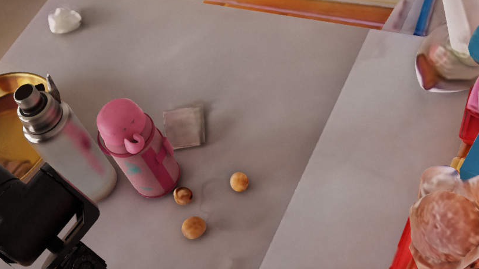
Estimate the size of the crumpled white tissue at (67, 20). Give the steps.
Physical size ~ 7.4 cm
Endpoints: (48, 20), (81, 20)
Size in the image = 81 - 48 = 33 px
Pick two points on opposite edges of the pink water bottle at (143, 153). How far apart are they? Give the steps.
Physical size ~ 8.9 cm
Endpoints: (122, 170), (163, 137)
Size in the image = sqrt((163 - 122)**2 + (170 - 137)**2) = 53 px
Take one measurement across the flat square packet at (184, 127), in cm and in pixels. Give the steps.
Physical size ~ 7.3 cm
Endpoints: (165, 129), (204, 126)
Size in the image = sqrt((204 - 165)**2 + (129 - 126)**2) = 39 px
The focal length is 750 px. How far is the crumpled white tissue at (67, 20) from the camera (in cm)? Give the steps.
Distance from the camera = focal length * physical size / size in the image = 750 * 7.4 / 33 = 168.2 cm
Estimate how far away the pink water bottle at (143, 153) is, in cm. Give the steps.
Distance from the camera = focal length * physical size / size in the image = 750 * 8.9 / 53 = 125.9 cm
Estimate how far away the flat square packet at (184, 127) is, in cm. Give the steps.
Distance from the camera = focal length * physical size / size in the image = 750 * 7.3 / 39 = 140.4 cm
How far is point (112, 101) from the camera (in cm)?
123.5
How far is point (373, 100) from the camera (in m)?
1.337
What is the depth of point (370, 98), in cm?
134.2
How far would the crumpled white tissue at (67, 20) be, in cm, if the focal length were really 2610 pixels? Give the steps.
Distance from the camera = focal length * physical size / size in the image = 2610 * 7.4 / 33 = 585.3 cm
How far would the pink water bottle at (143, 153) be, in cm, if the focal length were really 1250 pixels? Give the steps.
Distance from the camera = focal length * physical size / size in the image = 1250 * 8.9 / 53 = 209.9 cm
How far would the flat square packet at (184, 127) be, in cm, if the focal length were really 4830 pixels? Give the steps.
Distance from the camera = focal length * physical size / size in the image = 4830 * 7.3 / 39 = 904.1 cm
